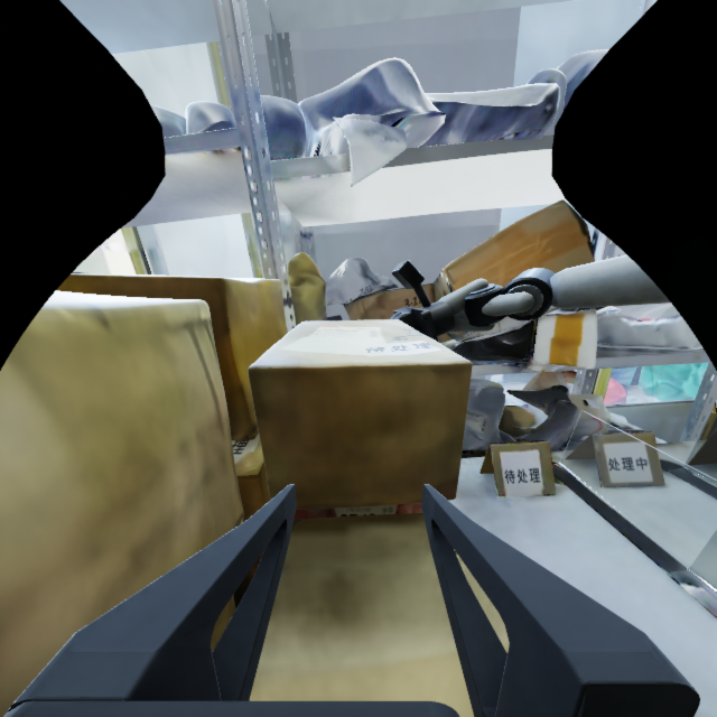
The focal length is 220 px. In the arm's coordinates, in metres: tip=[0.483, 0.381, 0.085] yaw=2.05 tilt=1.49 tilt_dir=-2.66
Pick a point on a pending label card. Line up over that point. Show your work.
Pending label card: at (517, 468)
Spot straight below the gripper: (368, 588)
Gap right in the picture ≈ 0.272 m
Gap up in the picture ≈ 0.237 m
Picture right, in the arm's axes = (cos(yaw), sin(yaw)) = (cos(2.05), sin(2.05)) = (-0.461, 0.887)
Picture up, in the arm's axes = (-sin(yaw), cos(yaw)) = (-0.887, -0.461)
Move = gap right × picture right + gap up × picture up = 0.272 × (-0.461, 0.887) + 0.237 × (-0.887, -0.461) = (-0.336, 0.132) m
Goal = tip + move = (0.483, 0.381) + (-0.336, 0.132) = (0.147, 0.513) m
Distance to move = √((-0.336)² + 0.132²) = 0.361 m
Lined up before the move (within 0.02 m)? 0.361 ≥ 0.02, so no
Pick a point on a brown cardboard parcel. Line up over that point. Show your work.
Brown cardboard parcel: at (317, 411)
Spot straight below the gripper: (368, 588)
Gap right in the picture ≈ -0.024 m
Gap up in the picture ≈ 0.034 m
Picture right, in the arm's axes = (cos(yaw), sin(yaw)) = (cos(2.05), sin(2.05)) = (-0.461, 0.887)
Picture up, in the arm's axes = (-sin(yaw), cos(yaw)) = (-0.887, -0.461)
Move = gap right × picture right + gap up × picture up = -0.024 × (-0.461, 0.887) + 0.034 × (-0.887, -0.461) = (-0.019, -0.037) m
Goal = tip + move = (0.483, 0.381) + (-0.019, -0.037) = (0.464, 0.344) m
Distance to move = √((-0.019)² + (-0.037)²) = 0.042 m
Lined up before the move (within 0.02 m)? 0.042 ≥ 0.02, so no
